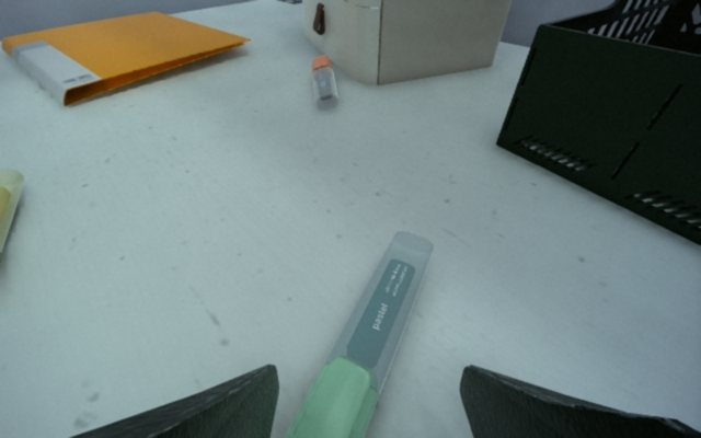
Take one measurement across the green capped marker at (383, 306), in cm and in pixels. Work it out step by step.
Real size ≈ 2.4 cm
Edges: (360, 294), (408, 319)
Size in pixels = √((408 − 360)² + (319 − 294)²) = 54 px
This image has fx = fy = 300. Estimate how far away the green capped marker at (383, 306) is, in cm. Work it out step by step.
Distance from the camera = focal length × real size ÷ size in pixels = 300 × 2.4 ÷ 54 = 13.3 cm
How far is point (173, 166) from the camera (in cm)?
24.6
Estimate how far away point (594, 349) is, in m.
0.137
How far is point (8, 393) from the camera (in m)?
0.127
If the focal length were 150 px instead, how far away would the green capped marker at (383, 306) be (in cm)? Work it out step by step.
Distance from the camera = focal length × real size ÷ size in pixels = 150 × 2.4 ÷ 54 = 6.7 cm
